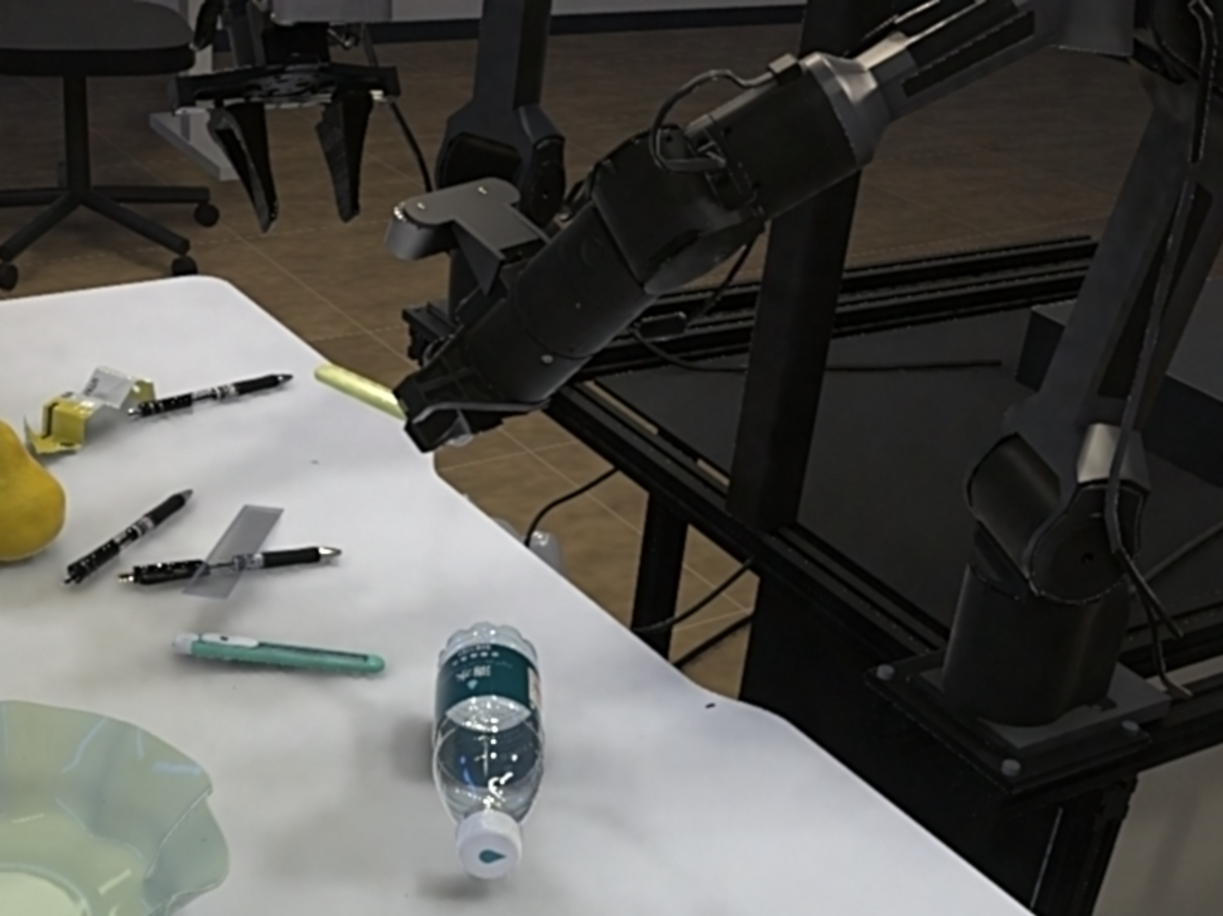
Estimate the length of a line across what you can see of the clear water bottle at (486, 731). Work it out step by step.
True size: about 5.9 cm
Edge pixels: (432, 731), (543, 731)
Apparent size = 543 - 432 = 111 px
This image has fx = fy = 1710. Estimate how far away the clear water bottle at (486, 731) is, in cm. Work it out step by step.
Depth = focal length * true size / apparent size = 1710 * 5.9 / 111 = 90.9 cm
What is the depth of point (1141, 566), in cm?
123.7
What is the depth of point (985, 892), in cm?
88.9
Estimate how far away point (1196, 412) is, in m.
1.366
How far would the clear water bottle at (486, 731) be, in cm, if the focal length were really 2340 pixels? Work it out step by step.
Depth = focal length * true size / apparent size = 2340 * 5.9 / 111 = 124.4 cm
